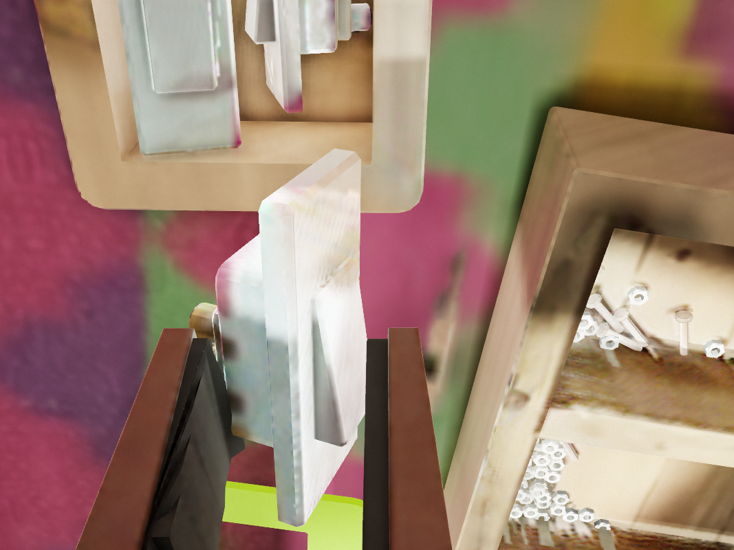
Give me the range from the camera to point x=478, y=532. Use mm.
=> 219 mm
Compare the white switch at pixel x=303, y=32 with point x=276, y=280: which one is closer to the camera?
=> Point x=276, y=280
Give the depth of point x=693, y=147 relative to the camera. Use mm.
=> 172 mm
Report the depth value at point x=591, y=310. Use mm.
=> 212 mm
What depth would a depth sensor at the camera report for point x=87, y=45? Use mm.
=> 150 mm
Camera-to-point x=343, y=237 range? Use mm.
=> 103 mm
what is distance of point x=593, y=491 to the camera
Use mm.
=> 254 mm
If you measured straight from the white switch at pixel x=303, y=32 to point x=343, y=237 with a ruler, what would you get? Use mm.
=> 74 mm
